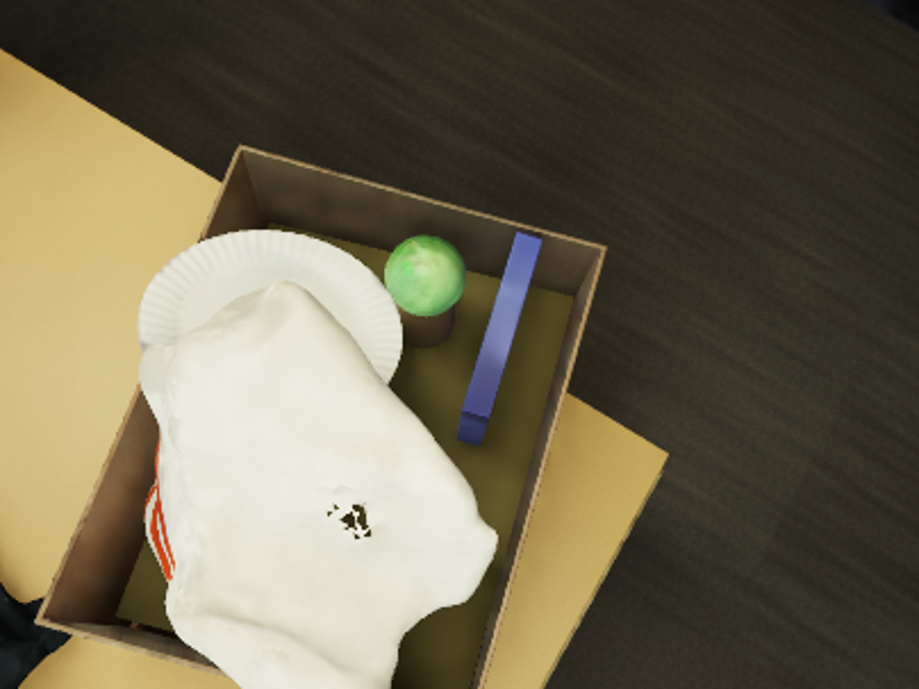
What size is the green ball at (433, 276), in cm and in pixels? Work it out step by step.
Actual span ≈ 7.7 cm
Edge pixels: (384, 276), (465, 276)
Apparent span = 465 - 384 = 81 px
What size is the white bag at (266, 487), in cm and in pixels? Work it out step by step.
Actual span ≈ 32.2 cm
Edge pixels: (153, 345), (397, 651)
Apparent span = sqrt((397 - 153)^2 + (651 - 345)^2) = 391 px
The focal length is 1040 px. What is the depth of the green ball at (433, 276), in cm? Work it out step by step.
Distance from the camera = focal length * actual span / apparent span = 1040 * 7.7 / 81 = 98.9 cm
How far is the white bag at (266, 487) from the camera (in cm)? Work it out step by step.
Distance from the camera = focal length * actual span / apparent span = 1040 * 32.2 / 391 = 85.6 cm
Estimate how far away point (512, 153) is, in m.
2.17
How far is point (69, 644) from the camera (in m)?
1.09
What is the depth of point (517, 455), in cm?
111.3
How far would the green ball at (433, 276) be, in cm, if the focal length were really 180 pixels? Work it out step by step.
Distance from the camera = focal length * actual span / apparent span = 180 * 7.7 / 81 = 17.1 cm
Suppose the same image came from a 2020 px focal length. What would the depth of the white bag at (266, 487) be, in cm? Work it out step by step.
Distance from the camera = focal length * actual span / apparent span = 2020 * 32.2 / 391 = 166.4 cm
